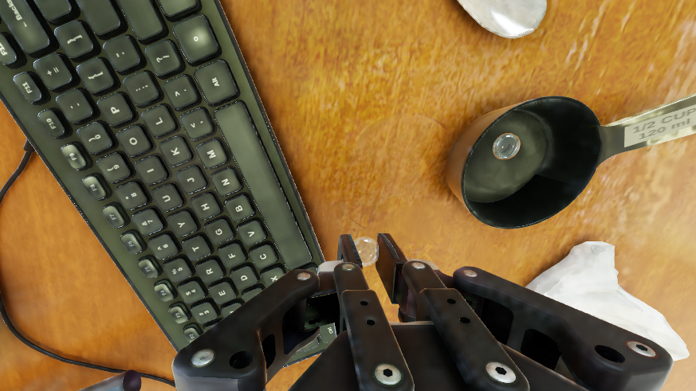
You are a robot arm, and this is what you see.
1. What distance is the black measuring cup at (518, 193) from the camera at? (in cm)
23.8 cm
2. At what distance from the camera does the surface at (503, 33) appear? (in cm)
19.4 cm
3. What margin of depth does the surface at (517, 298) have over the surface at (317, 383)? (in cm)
3.7 cm
